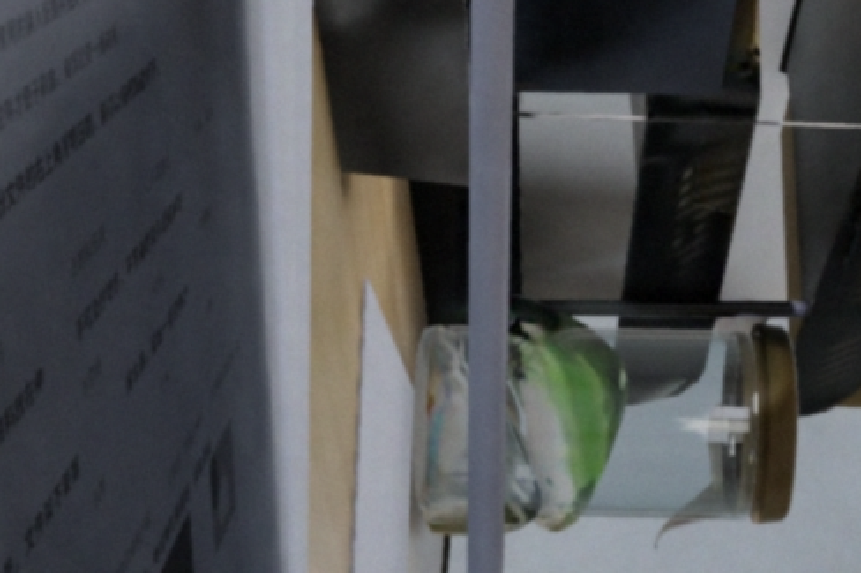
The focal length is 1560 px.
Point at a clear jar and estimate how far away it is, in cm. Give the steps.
Pixel: (655, 386)
Edges: (629, 518), (633, 327)
Apparent span = √((633 − 629)² + (518 − 327)²) = 191 px
Physical span ≈ 9.8 cm
Distance = focal length × physical span ÷ apparent span = 1560 × 9.8 ÷ 191 = 80.0 cm
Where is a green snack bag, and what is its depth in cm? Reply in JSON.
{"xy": [531, 321], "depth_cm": 81.0}
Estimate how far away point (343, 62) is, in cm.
46.8
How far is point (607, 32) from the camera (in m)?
0.519
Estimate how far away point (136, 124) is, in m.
0.229
